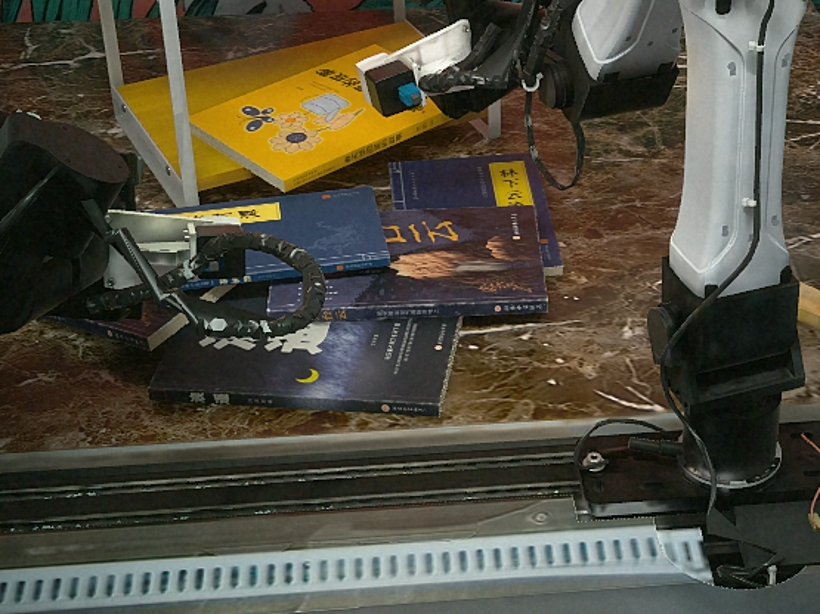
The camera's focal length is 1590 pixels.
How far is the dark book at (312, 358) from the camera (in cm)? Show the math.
Actual size ≈ 21.2 cm
Edges: (165, 350), (451, 366)
Size in pixels = sqrt((451 - 165)^2 + (366 - 350)^2) = 286 px
Distance = focal length * actual size / size in pixels = 1590 * 21.2 / 286 = 117.9 cm
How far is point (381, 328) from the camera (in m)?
1.192
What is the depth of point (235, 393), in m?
1.129
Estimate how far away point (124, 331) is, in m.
1.165
